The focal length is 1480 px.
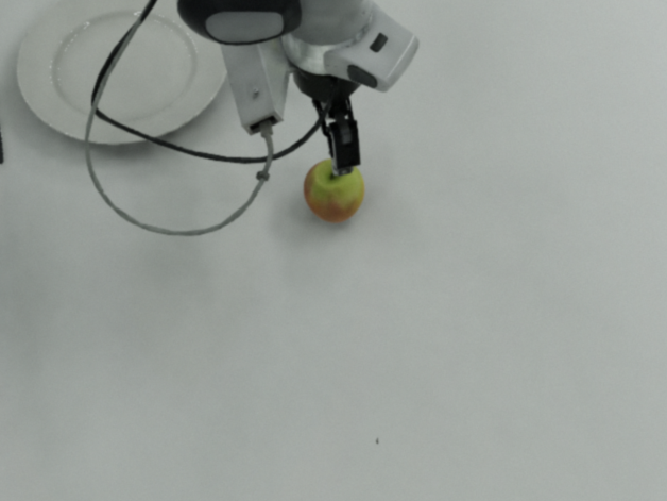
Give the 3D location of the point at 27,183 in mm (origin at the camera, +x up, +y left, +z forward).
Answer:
(77, 354, 1696)

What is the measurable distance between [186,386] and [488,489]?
33.0cm

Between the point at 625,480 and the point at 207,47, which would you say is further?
the point at 207,47

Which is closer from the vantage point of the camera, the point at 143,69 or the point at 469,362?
the point at 469,362

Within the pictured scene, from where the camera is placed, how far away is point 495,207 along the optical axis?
5.486ft

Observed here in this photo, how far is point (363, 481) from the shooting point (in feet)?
4.90

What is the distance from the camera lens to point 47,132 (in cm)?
173.6

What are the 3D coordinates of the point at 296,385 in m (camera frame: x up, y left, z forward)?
(-0.141, 0.039, 1.552)

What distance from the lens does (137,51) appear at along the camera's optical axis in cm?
178.9

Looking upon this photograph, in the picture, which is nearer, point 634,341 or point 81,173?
point 634,341

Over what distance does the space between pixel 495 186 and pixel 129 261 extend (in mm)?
424

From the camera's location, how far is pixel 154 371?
156.2cm

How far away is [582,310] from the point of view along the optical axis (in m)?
1.60

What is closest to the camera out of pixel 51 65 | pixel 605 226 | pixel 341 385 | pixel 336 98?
pixel 336 98

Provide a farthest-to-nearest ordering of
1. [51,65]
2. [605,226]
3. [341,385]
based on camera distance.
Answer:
[51,65] > [605,226] > [341,385]

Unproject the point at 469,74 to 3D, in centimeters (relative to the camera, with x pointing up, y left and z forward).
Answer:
(21.1, -16.4, 177.8)

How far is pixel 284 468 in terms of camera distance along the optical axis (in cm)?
150.1

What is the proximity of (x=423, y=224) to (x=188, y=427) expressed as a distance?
13.92 inches

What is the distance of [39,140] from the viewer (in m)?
1.73

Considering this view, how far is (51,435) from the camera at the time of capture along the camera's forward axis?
4.995 ft

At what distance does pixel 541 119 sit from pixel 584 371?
335 millimetres

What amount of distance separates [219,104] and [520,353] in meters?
0.48

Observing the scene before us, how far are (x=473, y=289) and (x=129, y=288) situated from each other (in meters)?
0.38
